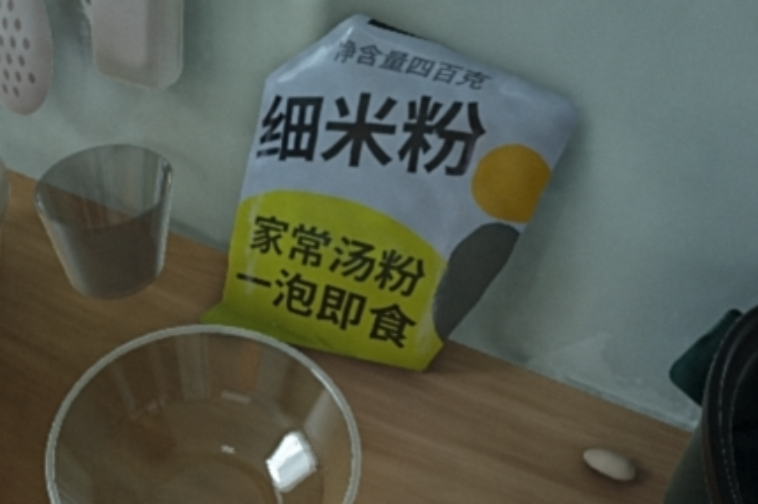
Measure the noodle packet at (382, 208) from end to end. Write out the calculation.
True span ≈ 13.5 cm
Endpoints: (249, 155), (508, 258)
Apparent span = sqrt((508 - 249)^2 + (258 - 155)^2) = 279 px
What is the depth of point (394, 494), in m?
0.302
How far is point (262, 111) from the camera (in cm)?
29.0
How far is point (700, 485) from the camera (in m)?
0.212
